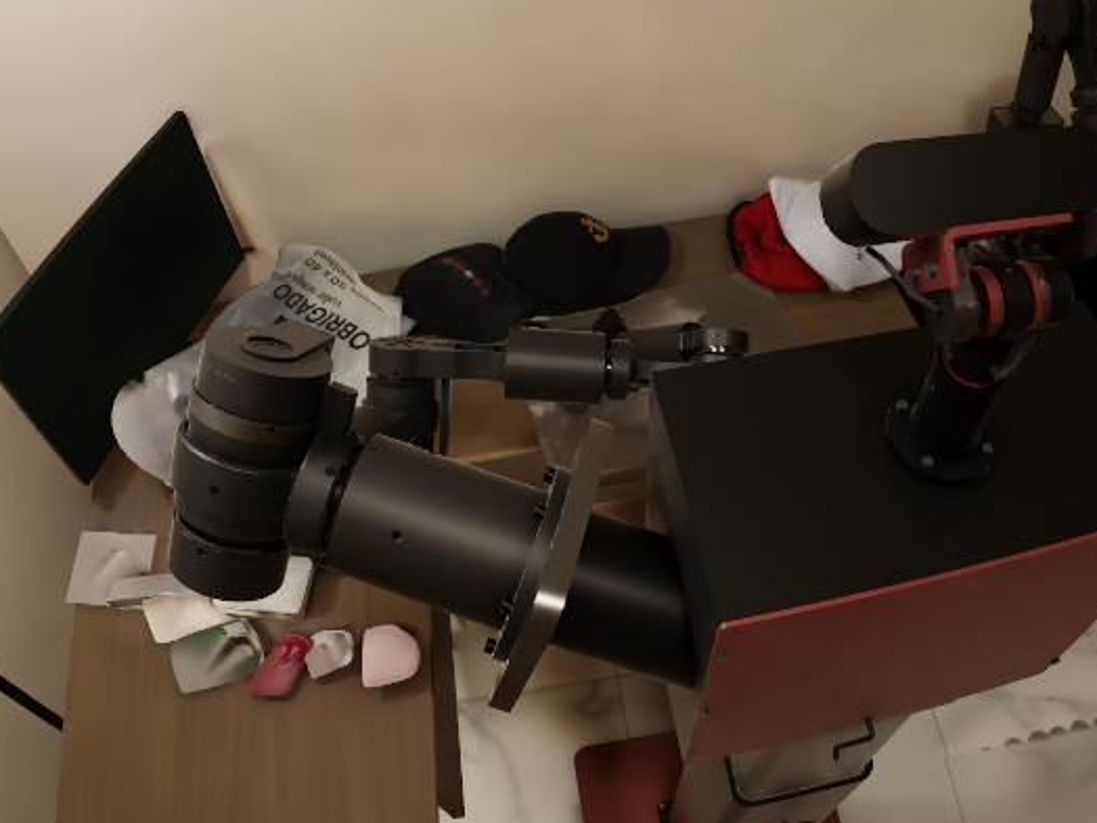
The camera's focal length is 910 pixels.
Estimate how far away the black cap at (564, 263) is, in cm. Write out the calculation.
Real size ≈ 23.6 cm
Edges: (502, 263), (667, 263)
Apparent size = 667 - 502 = 165 px
Distance = focal length * real size / apparent size = 910 * 23.6 / 165 = 130.2 cm
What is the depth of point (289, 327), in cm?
60.0
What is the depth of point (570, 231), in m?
1.238
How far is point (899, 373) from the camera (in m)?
0.501
